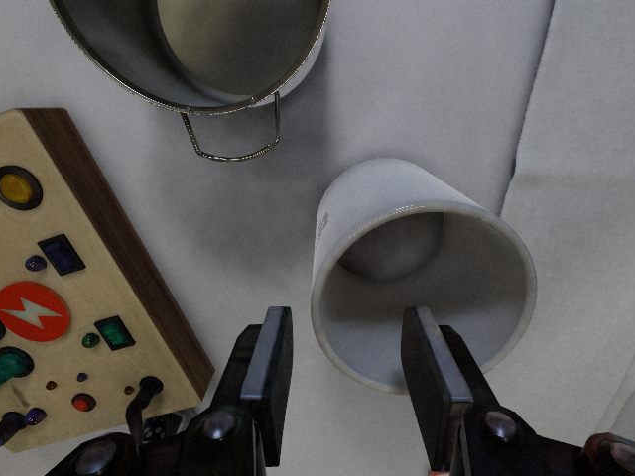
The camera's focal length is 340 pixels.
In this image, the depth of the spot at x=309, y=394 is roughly 26.2 cm.
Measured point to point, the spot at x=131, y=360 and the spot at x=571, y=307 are 29.4 cm apart.
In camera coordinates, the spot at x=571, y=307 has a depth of 22.4 cm.
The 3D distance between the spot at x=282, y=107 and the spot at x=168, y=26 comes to 6.7 cm.
